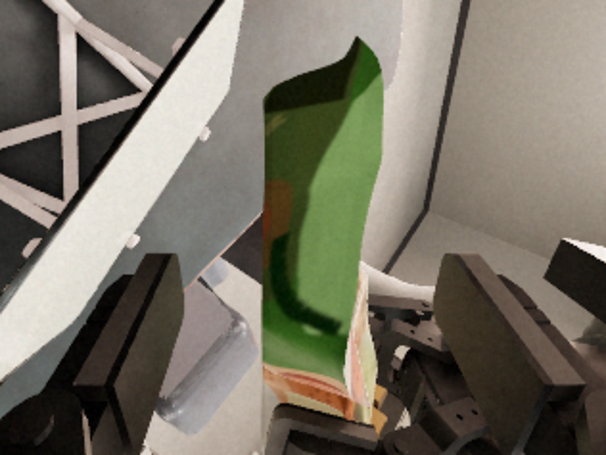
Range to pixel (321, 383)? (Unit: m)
around 0.109 meters
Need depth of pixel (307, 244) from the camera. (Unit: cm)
around 9.0 centimeters
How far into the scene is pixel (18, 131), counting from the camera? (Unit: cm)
around 26.7 centimeters
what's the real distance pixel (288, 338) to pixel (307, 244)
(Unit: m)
around 0.022 meters
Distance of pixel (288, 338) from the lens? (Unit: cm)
around 8.8 centimeters
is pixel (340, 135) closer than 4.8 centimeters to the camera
nope
